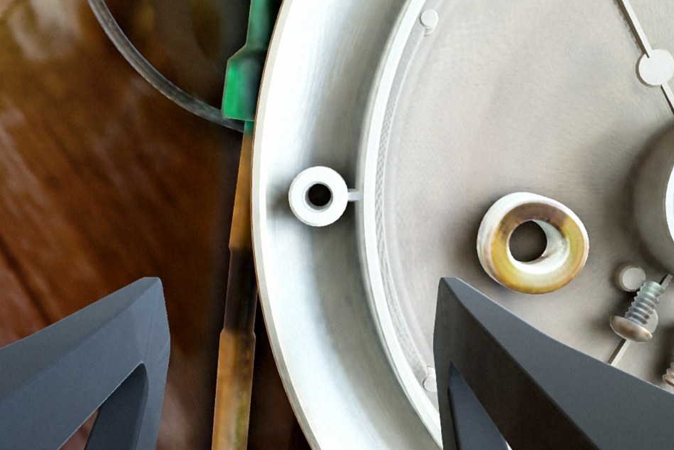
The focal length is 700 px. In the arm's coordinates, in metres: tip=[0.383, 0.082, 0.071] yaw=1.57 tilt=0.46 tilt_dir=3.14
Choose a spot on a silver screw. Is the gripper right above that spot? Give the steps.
Silver screw: at (635, 332)
Going straight down, the gripper lands at: (306, 288)
Error right in the image ≈ 0.068 m
Error up in the image ≈ -0.011 m
Image right, in the arm's axes = (cos(yaw), sin(yaw)) = (cos(1.57), sin(1.57)) = (0.001, 1.000)
Image up, in the arm's axes = (-sin(yaw), cos(yaw)) = (-1.000, 0.001)
Move = error right * image right + error up * image up = 0.068 * (0.001, 1.000) + (-0.011) * (-1.000, 0.001) = (0.011, 0.068) m
New position = tip + move = (0.383, 0.082) + (0.011, 0.068) = (0.394, 0.150) m
Distance to move = sqrt(0.011^2 + 0.068^2) = 0.069 m
Lined up (within 0.02 m)? 0.069 >= 0.02, so no
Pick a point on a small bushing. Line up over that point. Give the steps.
Small bushing: at (568, 252)
Going straight down, the gripper lands at: (306, 288)
Error right in the image ≈ 0.053 m
Error up in the image ≈ 0.006 m
Image right, in the arm's axes = (cos(yaw), sin(yaw)) = (cos(1.57), sin(1.57)) = (0.001, 1.000)
Image up, in the arm's axes = (-sin(yaw), cos(yaw)) = (-1.000, 0.001)
Move = error right * image right + error up * image up = 0.053 * (0.001, 1.000) + 0.006 * (-1.000, 0.001) = (-0.006, 0.053) m
New position = tip + move = (0.383, 0.082) + (-0.006, 0.053) = (0.377, 0.135) m
Distance to move = sqrt((-0.006)^2 + 0.053^2) = 0.053 m
Lined up before the move (within 0.02 m)? 0.053 >= 0.02, so no
